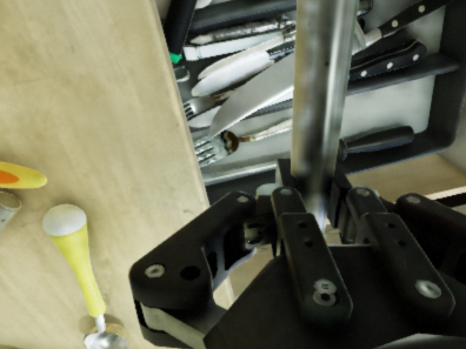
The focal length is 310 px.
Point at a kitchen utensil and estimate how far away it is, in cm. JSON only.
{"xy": [313, 138], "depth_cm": 12.9}
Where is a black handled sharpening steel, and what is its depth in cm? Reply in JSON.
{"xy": [383, 142], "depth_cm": 43.3}
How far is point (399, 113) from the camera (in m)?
0.44
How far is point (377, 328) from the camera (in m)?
0.07
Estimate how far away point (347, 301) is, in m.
0.07
